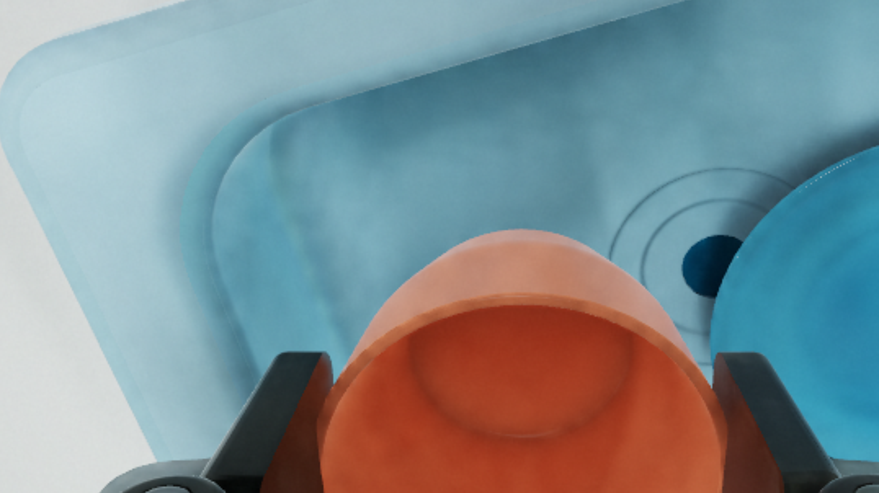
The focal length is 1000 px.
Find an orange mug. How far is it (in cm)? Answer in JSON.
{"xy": [595, 485], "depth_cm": 16.0}
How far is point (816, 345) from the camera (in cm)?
25.1
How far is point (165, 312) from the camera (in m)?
0.192
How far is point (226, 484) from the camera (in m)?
0.101
